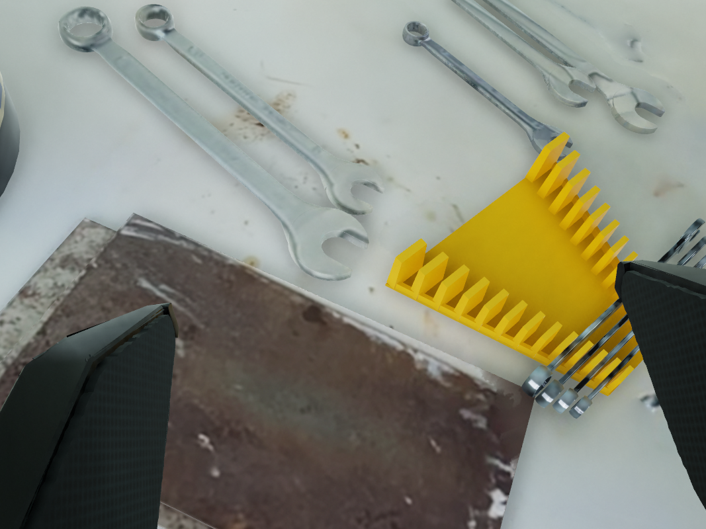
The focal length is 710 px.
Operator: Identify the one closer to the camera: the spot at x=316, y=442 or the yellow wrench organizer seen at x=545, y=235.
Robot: the spot at x=316, y=442
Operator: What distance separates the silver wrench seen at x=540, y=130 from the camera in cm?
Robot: 36.8 centimeters
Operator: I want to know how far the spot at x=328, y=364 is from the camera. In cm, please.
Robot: 28.7 centimeters
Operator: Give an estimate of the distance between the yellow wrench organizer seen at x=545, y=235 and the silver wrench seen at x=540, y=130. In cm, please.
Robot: 6.3 centimeters
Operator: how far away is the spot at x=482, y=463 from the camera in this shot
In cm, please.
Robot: 27.4 centimeters
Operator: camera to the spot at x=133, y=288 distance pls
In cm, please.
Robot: 29.4 centimeters
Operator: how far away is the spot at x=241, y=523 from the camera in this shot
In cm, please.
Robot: 25.3 centimeters
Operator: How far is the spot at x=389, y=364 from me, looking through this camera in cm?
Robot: 29.1 centimeters
